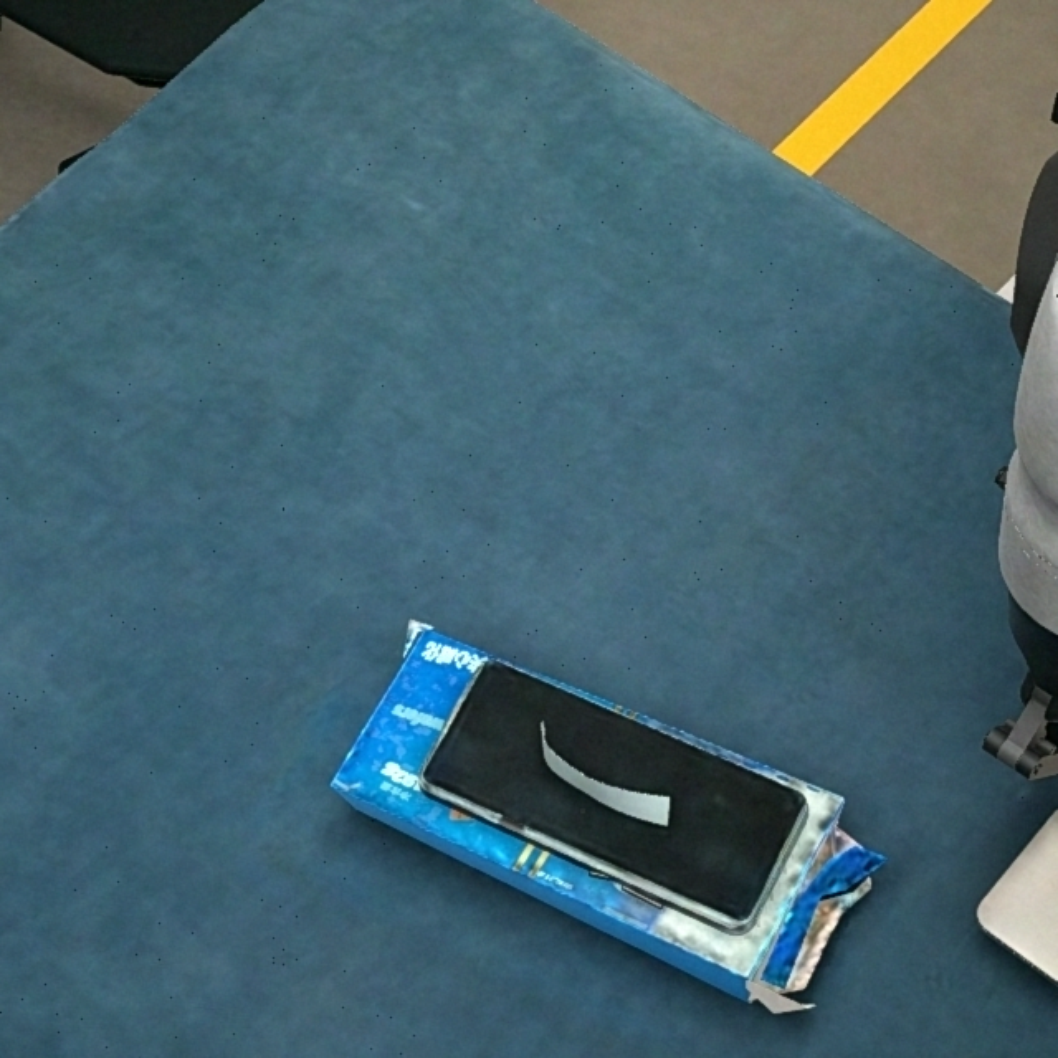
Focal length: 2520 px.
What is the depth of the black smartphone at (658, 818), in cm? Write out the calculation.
Physical size ≈ 16.7 cm
Endpoints: (443, 725), (781, 872)
Apparent size = sqrt((781 - 443)^2 + (872 - 725)^2) = 369 px
Distance = focal length * physical size / apparent size = 2520 * 16.7 / 369 = 114.0 cm
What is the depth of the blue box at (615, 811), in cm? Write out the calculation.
Physical size ≈ 23.1 cm
Endpoints: (383, 697), (837, 921)
Apparent size = sqrt((837 - 383)^2 + (921 - 697)^2) = 506 px
Distance = focal length * physical size / apparent size = 2520 * 23.1 / 506 = 115.0 cm
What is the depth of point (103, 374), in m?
1.321
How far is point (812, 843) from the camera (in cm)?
112.8
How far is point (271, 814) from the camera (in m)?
1.191
